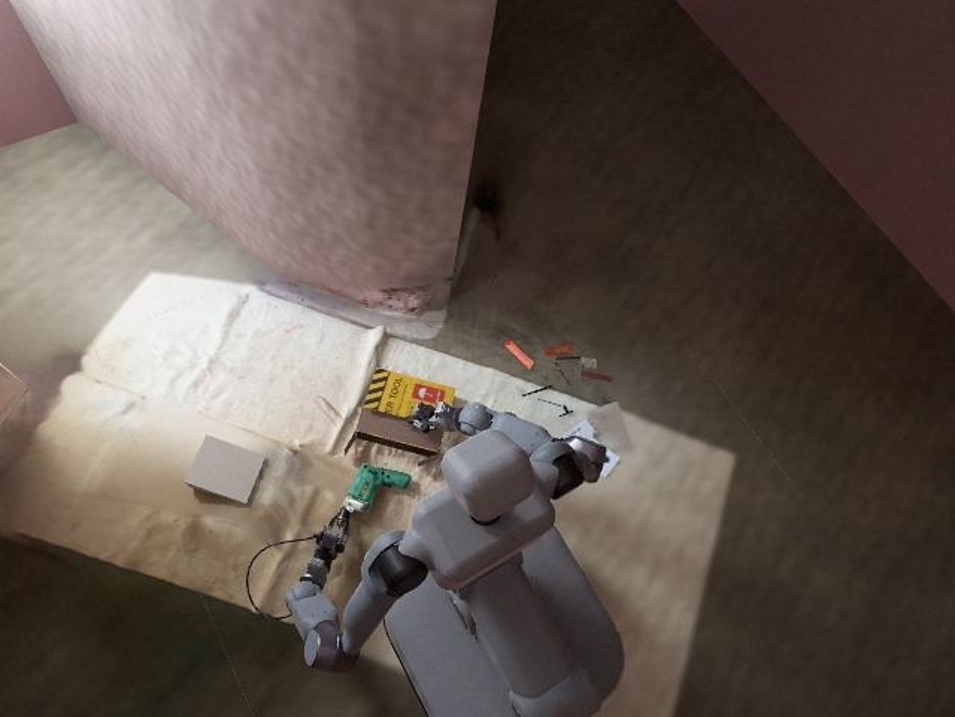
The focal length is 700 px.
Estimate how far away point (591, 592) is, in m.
2.04
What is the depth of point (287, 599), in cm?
199.9
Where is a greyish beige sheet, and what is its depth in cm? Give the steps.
Pixel: (608, 427)
Endpoints: (601, 406), (616, 452)
Span in pixels = sqrt((616 - 601)^2 + (452 - 406)^2) = 48 px
Real span ≈ 17.4 cm
Distance = focal length * real span / span in pixels = 700 * 17.4 / 48 = 253.7 cm
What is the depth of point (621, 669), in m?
1.98
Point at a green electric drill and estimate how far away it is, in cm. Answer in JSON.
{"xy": [363, 501], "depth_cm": 226.4}
